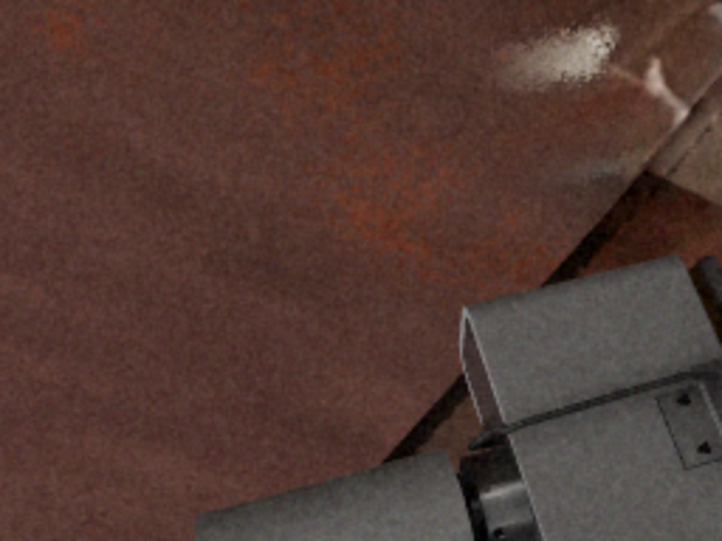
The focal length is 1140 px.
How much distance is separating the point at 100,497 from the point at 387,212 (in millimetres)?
292

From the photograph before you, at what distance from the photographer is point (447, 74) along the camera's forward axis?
553mm

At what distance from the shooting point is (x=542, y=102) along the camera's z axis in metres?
0.564

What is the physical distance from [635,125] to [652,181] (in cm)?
6.4

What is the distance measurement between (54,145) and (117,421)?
202 mm

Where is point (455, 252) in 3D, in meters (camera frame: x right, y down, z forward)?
(0.052, -0.010, 0.628)

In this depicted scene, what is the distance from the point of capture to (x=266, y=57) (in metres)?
0.548

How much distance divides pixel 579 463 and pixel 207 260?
1.013 ft

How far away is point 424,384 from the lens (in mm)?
698

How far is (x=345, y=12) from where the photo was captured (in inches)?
20.94

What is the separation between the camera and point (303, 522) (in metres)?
0.367

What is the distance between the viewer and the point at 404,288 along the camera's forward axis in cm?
64.6

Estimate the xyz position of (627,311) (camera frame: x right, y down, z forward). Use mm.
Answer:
(95, 15, 399)

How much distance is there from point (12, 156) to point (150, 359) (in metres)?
0.151

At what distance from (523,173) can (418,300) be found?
0.104m

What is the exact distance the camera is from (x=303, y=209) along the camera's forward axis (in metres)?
0.608

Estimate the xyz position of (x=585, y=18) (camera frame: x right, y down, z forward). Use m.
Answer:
(0.106, -0.120, 0.532)

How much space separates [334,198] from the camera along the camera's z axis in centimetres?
60.4
